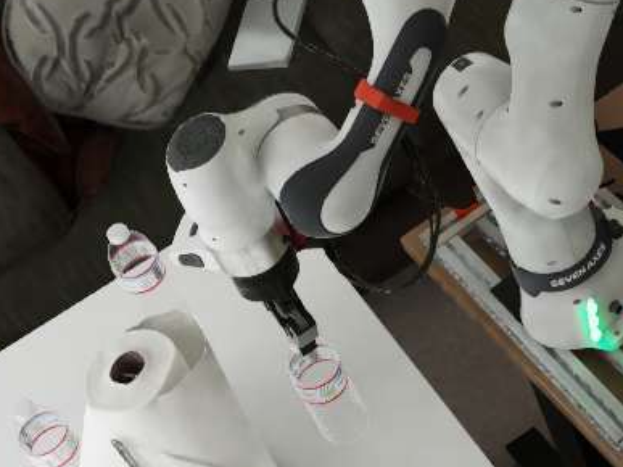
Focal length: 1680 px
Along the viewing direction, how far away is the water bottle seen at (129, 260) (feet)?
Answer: 7
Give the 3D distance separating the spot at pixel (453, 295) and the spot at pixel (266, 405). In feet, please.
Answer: 1
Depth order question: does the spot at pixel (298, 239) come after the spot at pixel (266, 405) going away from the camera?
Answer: Nope.
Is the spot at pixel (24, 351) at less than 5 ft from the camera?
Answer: Nope.
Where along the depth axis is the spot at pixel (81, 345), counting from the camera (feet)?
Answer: 8
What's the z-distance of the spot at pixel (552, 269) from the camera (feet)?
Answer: 7
